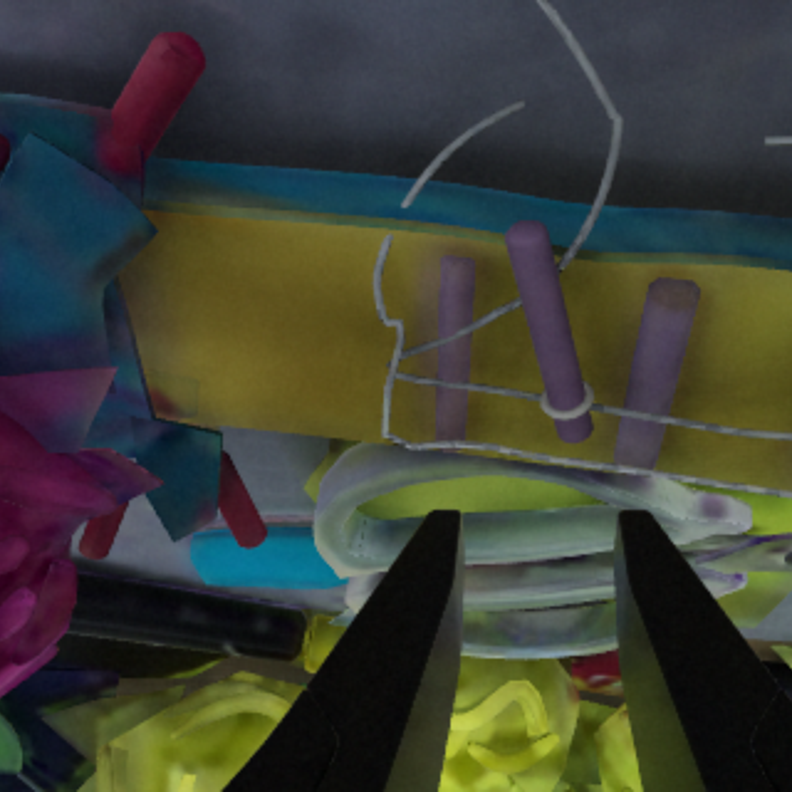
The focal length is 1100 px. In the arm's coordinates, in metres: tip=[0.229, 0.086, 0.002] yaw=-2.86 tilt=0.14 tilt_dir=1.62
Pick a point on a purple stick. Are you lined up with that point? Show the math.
Purple stick: pixel (548, 337)
Going straight down, the gripper lands at: (543, 375)
Gap right in the picture ~ 0.001 m
Gap up in the picture ~ 0.009 m
Picture right, in the arm's axes = (cos(yaw), sin(yaw)) = (cos(-2.86), sin(-2.86)) = (-0.961, -0.278)
Picture up, in the arm's axes = (-sin(yaw), cos(yaw)) = (0.278, -0.961)
Move = gap right * picture right + gap up * picture up = 0.001 * (-0.961, -0.278) + 0.009 * (0.278, -0.961) = (0.002, -0.009) m
Target = tip + move = (0.229, 0.086) + (0.002, -0.009) = (0.231, 0.077) m
Length of the move = sqrt(0.002**2 + (-0.009)**2) = 0.009 m
Lined up (within 0.02 m)? 0.009 < 0.02, so yes
